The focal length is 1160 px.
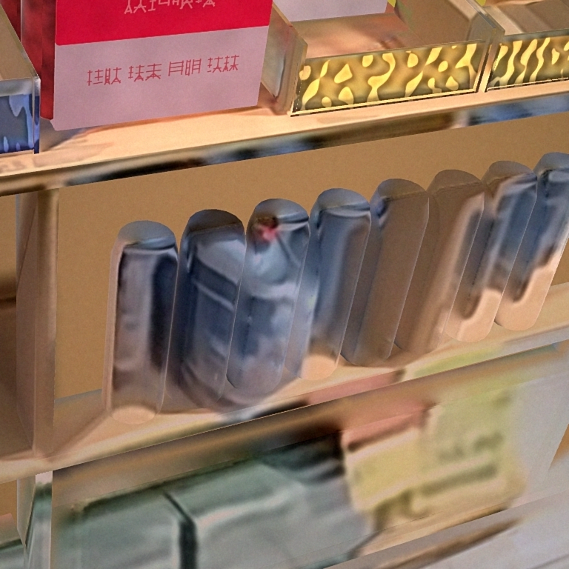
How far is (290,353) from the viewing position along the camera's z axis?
126.3 centimetres

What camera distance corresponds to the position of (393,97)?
1.075 metres

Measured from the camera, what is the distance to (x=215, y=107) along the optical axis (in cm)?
101.9

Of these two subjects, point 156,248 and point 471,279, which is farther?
point 471,279

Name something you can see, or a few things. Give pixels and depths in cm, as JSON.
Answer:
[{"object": "cylindrical container", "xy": [126, 347], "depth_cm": 111.6}]

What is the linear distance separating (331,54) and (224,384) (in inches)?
14.22

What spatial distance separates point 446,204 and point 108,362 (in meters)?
0.383

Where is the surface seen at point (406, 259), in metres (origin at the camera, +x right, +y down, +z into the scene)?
(0.127, -0.026, 1.206)

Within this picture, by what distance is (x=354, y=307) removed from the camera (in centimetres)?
126.0

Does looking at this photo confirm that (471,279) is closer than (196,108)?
No

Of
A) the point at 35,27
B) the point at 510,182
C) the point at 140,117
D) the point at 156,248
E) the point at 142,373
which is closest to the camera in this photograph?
the point at 35,27

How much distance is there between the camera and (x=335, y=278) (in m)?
1.179

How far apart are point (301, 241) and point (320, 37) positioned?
207mm

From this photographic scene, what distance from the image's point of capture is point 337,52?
113.1cm

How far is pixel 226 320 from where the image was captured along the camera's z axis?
114.5 cm

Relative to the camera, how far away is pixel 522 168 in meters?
1.258

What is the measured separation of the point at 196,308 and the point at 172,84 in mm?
241

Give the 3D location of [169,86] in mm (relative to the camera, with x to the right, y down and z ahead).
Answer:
(-98, -168, 982)
